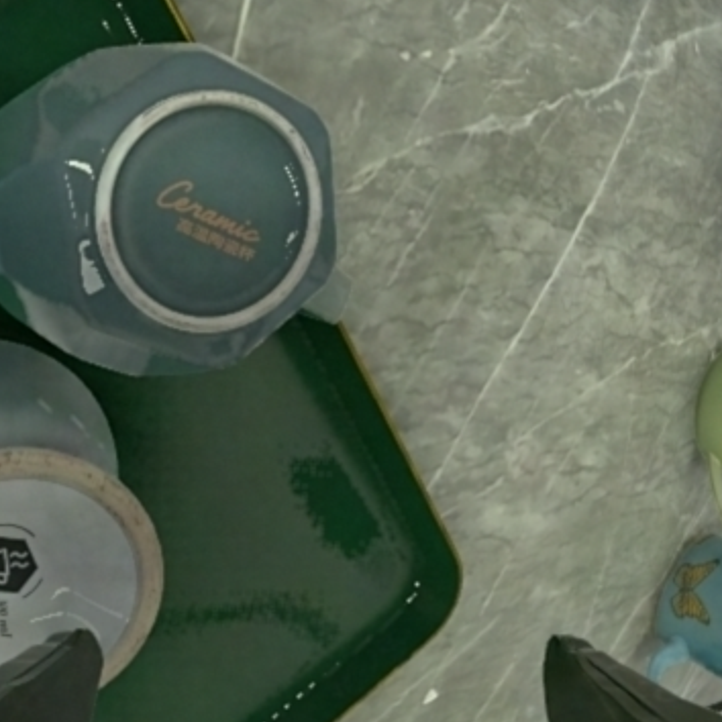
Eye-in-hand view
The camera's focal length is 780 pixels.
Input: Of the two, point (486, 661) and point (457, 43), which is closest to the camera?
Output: Should be point (457, 43).
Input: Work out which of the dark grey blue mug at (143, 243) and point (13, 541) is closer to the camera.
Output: Looks like the dark grey blue mug at (143, 243).
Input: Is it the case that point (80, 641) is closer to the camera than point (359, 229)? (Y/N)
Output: Y.
